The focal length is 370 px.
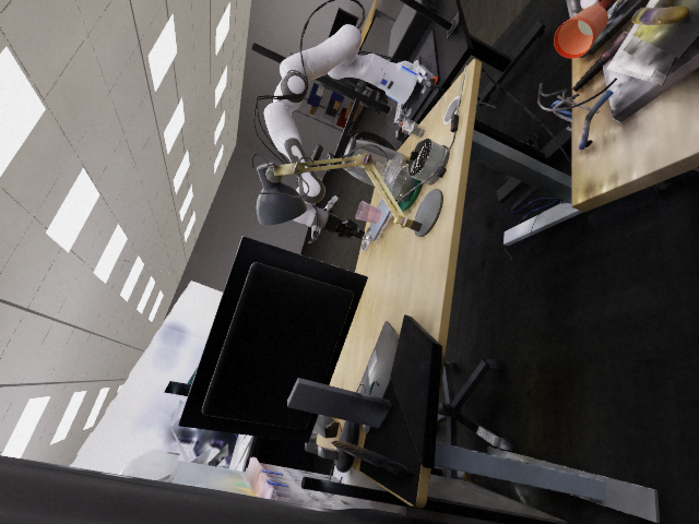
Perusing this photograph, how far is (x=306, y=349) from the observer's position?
0.976 m

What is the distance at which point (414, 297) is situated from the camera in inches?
39.68

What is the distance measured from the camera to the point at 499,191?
81.22 inches

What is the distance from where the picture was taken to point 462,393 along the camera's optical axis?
68.80 inches

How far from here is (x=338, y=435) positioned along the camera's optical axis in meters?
1.207

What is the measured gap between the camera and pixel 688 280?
111.6 centimetres

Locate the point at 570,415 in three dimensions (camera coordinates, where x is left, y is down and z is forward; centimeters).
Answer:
(-79.3, 55.0, 133.0)

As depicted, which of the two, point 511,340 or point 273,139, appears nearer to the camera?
point 273,139

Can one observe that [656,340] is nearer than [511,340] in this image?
Yes

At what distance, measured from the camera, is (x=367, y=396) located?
91.1 cm

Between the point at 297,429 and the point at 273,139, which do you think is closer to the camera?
the point at 297,429

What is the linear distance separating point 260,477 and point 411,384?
0.614 metres

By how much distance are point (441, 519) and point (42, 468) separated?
1005 millimetres

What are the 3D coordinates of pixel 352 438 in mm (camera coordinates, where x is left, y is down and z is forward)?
(-8, 487, 1024)

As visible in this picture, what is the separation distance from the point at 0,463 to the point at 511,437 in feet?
5.310

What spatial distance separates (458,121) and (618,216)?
79.8 cm

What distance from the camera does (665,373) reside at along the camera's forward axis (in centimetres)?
109.3
